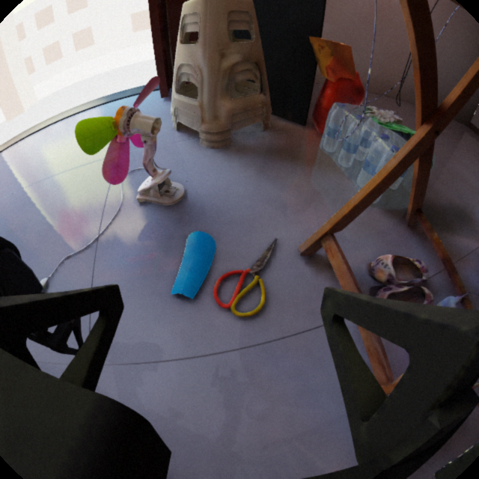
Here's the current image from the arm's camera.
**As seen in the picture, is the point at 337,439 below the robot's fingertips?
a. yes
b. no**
a

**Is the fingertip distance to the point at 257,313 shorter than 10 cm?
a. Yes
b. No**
b

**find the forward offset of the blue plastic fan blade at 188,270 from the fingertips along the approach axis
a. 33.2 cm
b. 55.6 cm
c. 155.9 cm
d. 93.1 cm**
a

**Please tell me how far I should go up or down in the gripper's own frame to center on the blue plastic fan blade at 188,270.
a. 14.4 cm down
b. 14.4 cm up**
a

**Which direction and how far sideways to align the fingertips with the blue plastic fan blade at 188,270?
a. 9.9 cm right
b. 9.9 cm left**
b

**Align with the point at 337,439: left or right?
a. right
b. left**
a

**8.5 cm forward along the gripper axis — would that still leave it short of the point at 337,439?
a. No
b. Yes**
a

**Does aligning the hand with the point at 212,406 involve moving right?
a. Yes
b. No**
b

